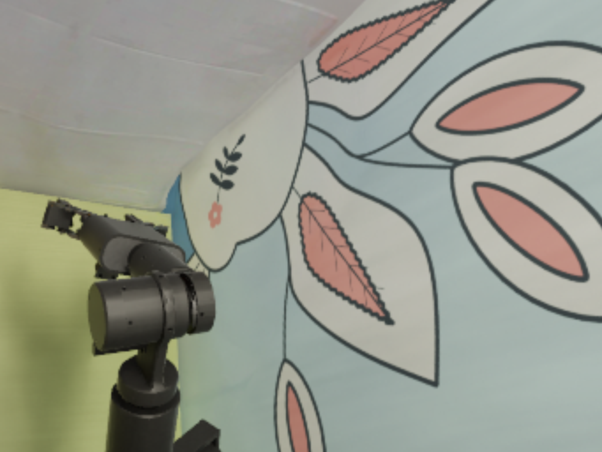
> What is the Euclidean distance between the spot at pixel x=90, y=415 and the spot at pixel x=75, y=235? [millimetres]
389
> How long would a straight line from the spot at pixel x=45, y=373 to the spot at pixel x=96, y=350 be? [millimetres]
508
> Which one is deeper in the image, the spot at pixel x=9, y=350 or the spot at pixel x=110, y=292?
spot at pixel x=9, y=350
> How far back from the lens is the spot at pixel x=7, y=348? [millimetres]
1047
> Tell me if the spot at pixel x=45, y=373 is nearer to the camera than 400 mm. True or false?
false
